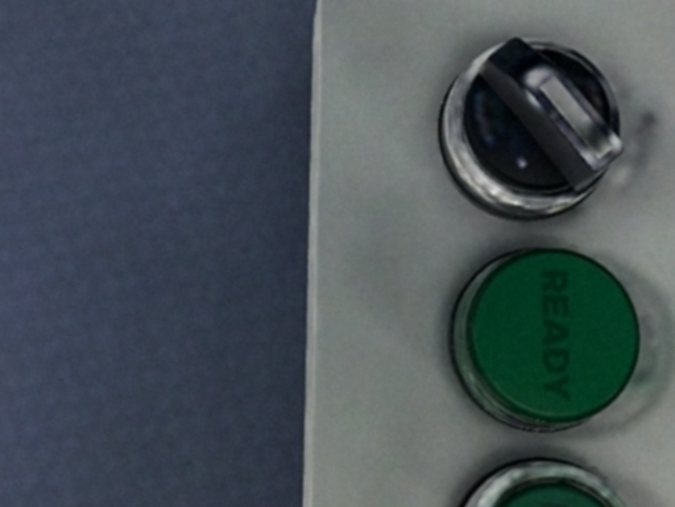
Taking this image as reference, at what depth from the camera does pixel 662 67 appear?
208 millimetres

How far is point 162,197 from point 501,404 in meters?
0.110

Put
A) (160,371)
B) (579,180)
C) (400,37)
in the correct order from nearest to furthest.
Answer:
(579,180), (400,37), (160,371)

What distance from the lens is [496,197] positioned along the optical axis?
194mm

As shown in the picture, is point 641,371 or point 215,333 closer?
point 641,371

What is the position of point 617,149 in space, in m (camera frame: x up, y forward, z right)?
(0.015, 0.177, 0.041)

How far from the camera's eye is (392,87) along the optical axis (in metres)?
0.206

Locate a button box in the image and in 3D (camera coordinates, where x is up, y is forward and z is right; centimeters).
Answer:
(442, 503), at (-4.0, 19.7, 1.7)

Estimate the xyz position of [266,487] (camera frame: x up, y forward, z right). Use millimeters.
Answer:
(-49, 263, -15)

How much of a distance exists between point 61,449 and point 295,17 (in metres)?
0.108

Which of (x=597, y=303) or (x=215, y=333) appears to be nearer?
(x=597, y=303)

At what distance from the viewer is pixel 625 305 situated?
0.188 metres

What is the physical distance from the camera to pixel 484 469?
198 mm

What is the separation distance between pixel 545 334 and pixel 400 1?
0.206ft

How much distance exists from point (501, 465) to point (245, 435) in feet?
0.268

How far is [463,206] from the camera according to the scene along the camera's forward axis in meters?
0.203

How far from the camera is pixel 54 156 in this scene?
27.0 cm

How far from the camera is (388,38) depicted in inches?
8.14
